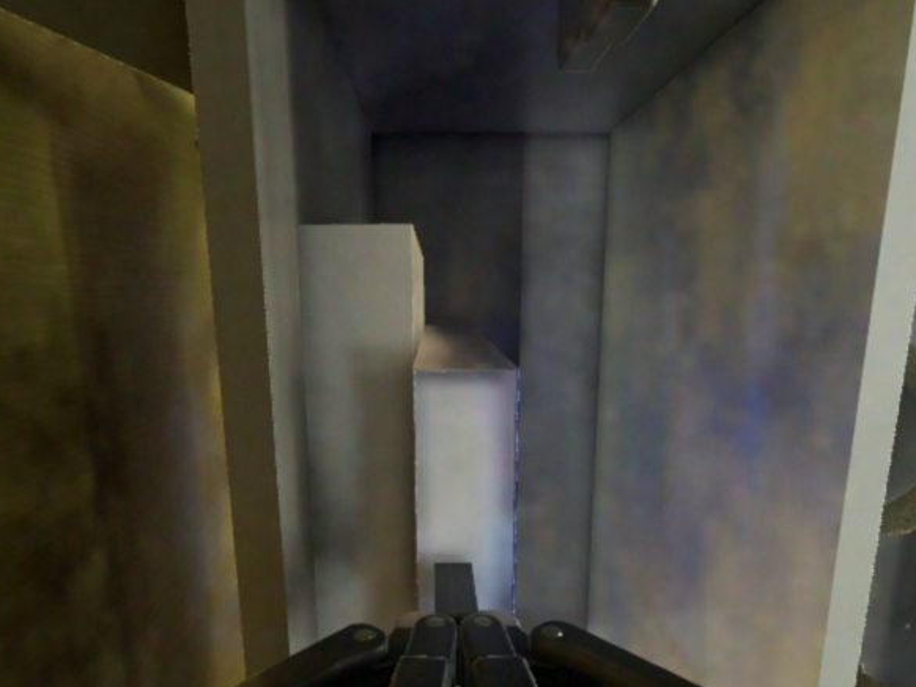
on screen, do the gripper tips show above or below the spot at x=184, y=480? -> below
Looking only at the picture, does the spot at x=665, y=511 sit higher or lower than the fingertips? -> higher
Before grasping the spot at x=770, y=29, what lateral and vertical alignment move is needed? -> 13.3 centimetres right, 21.7 centimetres up
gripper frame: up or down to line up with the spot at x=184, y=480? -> down
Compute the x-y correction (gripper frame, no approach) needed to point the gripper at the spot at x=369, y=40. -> 3.9 centimetres left, 23.2 centimetres up
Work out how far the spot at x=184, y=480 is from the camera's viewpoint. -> 39.1 centimetres
